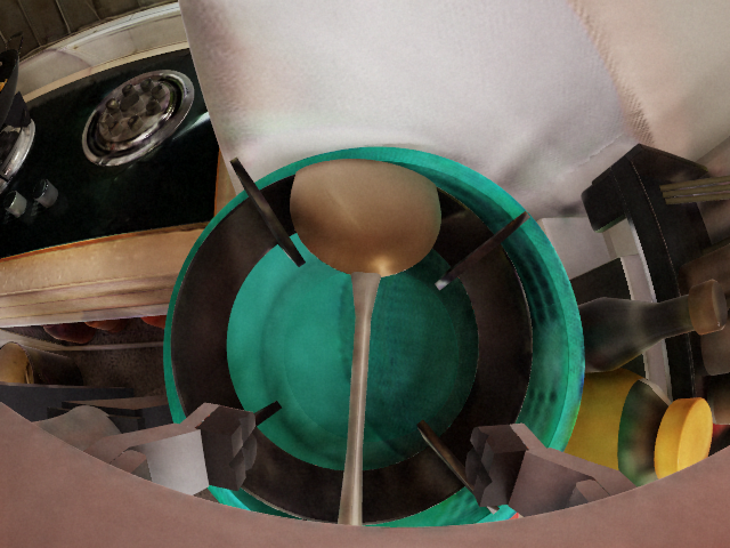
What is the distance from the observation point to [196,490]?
0.063 metres

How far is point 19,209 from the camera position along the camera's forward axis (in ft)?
1.132

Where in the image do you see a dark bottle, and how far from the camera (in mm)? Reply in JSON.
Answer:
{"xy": [608, 341], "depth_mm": 200}

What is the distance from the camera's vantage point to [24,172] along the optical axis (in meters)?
0.374

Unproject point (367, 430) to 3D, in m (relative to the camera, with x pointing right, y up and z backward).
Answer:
(0.002, -0.136, -0.266)

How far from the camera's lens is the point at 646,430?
158mm

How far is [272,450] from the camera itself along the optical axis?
0.191 metres

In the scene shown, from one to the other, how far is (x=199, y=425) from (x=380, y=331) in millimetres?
230

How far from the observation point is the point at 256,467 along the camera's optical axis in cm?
17.8

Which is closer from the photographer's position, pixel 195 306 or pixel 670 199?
pixel 195 306

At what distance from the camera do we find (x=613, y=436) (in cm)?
17.8

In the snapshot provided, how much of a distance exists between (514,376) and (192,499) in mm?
215

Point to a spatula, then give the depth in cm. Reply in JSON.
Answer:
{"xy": [356, 216], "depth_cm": 17.2}

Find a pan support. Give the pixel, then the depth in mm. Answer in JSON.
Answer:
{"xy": [505, 297], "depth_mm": 217}

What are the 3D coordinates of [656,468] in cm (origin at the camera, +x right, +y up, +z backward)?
(20.0, -13.4, -13.5)

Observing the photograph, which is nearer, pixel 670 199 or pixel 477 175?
pixel 477 175

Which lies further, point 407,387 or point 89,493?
point 407,387

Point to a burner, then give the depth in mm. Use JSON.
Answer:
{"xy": [163, 110], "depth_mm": 435}

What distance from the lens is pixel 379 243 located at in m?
0.165

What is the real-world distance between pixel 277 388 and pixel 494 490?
0.809 ft

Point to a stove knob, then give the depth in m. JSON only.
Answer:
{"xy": [46, 193], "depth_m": 0.345}
